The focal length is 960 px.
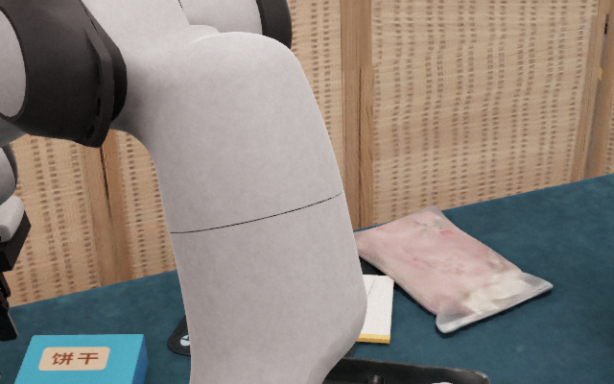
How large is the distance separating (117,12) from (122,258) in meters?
1.283

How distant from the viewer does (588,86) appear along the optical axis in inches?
74.62

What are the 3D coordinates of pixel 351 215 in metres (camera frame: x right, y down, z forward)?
(0.091, 0.048, 1.954)

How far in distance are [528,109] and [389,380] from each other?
87.4cm

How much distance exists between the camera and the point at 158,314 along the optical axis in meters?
1.358

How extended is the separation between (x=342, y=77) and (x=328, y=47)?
0.223 feet

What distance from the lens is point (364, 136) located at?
73.70 inches

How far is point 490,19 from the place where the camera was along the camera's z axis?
1.800 meters

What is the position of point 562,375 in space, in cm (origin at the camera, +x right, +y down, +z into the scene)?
(32.9, 23.6, 122.9)

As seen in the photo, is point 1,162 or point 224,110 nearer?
point 224,110

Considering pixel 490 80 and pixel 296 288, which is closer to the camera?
pixel 296 288

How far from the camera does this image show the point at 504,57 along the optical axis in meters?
1.841

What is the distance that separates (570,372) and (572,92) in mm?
813

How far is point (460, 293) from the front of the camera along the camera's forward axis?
4.428 feet

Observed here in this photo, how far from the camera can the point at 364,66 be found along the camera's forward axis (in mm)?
1798

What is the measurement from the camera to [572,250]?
1479 millimetres

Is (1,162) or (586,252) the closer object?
(1,162)

